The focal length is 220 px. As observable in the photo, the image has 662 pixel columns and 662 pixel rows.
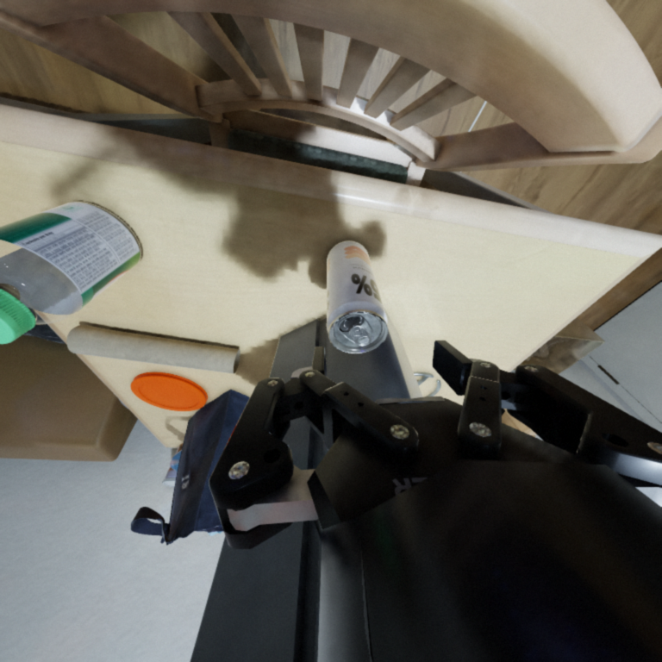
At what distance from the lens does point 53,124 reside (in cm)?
21.6

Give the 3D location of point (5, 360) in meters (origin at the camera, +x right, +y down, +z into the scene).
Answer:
(-0.957, 0.087, 0.661)

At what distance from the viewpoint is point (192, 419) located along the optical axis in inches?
23.91

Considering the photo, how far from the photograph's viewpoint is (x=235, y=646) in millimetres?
155

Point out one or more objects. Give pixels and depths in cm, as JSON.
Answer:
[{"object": "drink can", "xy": [348, 333], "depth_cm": 20.8}, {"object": "plastic bottle", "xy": [78, 238], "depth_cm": 21.9}, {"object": "cardboard tube", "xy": [102, 338], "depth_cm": 36.4}, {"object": "round disc", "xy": [185, 400], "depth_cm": 54.5}]

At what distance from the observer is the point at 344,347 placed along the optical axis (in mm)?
220

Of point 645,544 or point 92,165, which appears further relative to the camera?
point 92,165

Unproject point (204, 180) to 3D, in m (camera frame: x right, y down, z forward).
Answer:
(-0.136, -0.162, 0.243)

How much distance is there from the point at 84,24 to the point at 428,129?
94.9cm

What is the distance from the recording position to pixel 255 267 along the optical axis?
1.031 ft

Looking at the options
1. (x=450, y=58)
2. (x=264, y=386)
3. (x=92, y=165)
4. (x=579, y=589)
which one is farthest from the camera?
(x=92, y=165)

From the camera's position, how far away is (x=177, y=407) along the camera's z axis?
56.8 centimetres

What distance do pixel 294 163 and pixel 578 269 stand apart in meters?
0.414

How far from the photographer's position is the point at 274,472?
2.62 inches

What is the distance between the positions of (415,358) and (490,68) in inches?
15.42

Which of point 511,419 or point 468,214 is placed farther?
point 511,419

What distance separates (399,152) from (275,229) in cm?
39.0

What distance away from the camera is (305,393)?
0.114 meters
